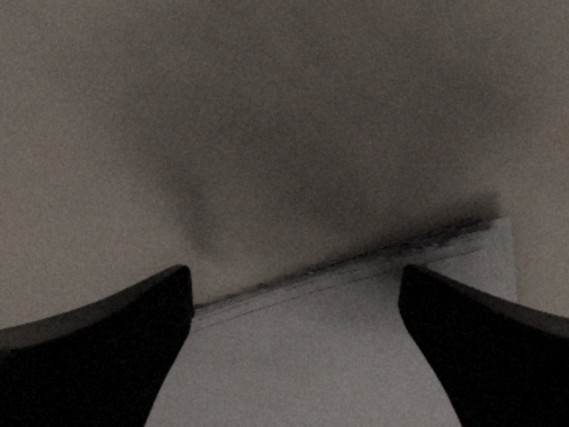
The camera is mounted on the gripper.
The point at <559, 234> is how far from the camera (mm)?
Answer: 130 millimeters
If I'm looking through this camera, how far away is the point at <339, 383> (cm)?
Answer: 15.0 centimeters
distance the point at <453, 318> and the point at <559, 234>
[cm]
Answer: 9.8 centimeters
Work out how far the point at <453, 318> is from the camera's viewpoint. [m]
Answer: 0.079 meters
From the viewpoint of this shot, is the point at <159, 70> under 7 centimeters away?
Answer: no
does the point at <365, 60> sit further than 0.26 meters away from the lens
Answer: no
